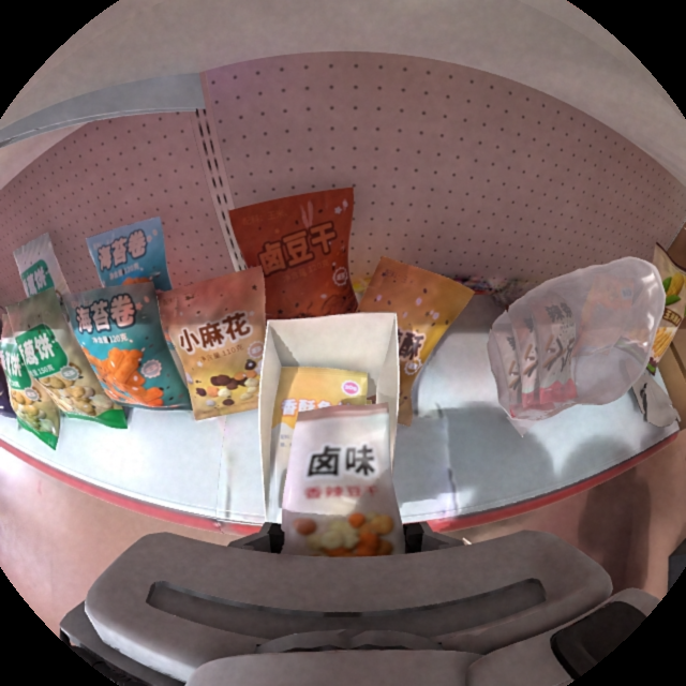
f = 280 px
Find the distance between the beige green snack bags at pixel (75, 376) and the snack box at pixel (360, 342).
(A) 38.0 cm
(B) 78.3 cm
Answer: (A) 38.0 cm
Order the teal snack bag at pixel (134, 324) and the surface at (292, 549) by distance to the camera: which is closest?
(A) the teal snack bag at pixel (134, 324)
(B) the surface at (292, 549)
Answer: (B) the surface at (292, 549)
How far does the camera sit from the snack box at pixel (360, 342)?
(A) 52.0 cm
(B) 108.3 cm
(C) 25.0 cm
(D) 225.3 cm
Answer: (C) 25.0 cm
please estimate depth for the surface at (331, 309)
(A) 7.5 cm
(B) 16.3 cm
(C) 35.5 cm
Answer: (C) 35.5 cm
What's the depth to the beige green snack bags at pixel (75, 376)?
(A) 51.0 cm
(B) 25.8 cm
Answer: (B) 25.8 cm
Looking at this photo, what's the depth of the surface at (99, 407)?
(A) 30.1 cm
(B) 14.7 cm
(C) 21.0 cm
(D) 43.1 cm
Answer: (A) 30.1 cm
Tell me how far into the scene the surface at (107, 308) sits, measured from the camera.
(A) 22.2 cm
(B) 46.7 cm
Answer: (A) 22.2 cm
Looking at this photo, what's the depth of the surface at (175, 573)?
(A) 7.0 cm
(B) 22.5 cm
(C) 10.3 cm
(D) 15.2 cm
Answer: (A) 7.0 cm
